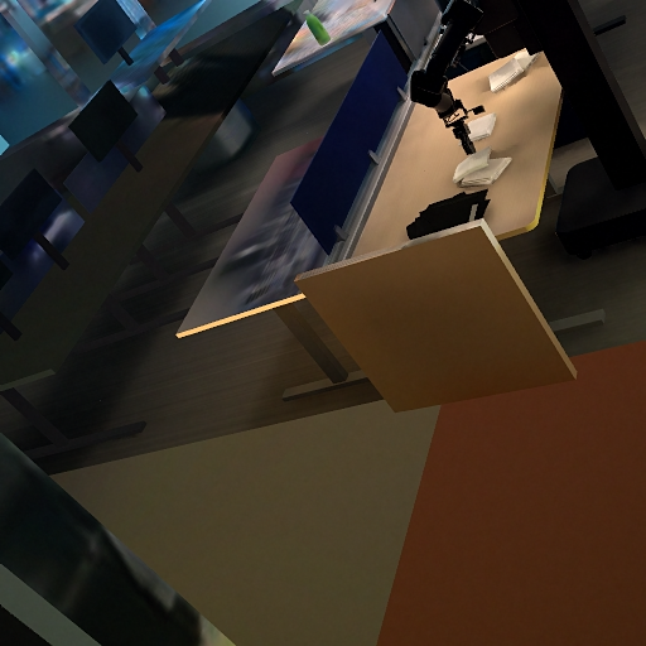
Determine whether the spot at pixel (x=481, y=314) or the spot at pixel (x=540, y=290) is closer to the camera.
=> spot at pixel (x=481, y=314)
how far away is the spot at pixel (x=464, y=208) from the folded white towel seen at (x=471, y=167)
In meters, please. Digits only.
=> 0.32
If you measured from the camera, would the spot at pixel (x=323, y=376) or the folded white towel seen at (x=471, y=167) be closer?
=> folded white towel seen at (x=471, y=167)
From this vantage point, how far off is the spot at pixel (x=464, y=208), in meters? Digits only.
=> 3.71
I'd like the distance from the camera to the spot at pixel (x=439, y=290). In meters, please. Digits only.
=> 3.74
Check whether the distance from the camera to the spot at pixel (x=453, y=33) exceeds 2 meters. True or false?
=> True.
